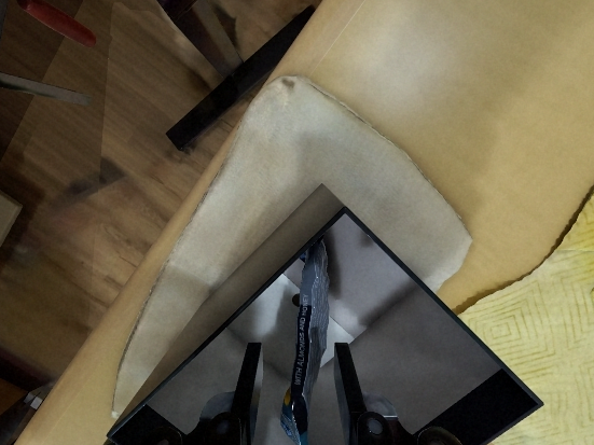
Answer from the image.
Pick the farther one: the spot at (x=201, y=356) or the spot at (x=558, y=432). The spot at (x=558, y=432).
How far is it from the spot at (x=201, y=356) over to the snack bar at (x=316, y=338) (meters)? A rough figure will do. Around 0.09 m.
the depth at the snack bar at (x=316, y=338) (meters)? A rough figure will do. Around 0.16 m.
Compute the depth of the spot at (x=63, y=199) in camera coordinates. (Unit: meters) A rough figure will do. Around 1.01 m.
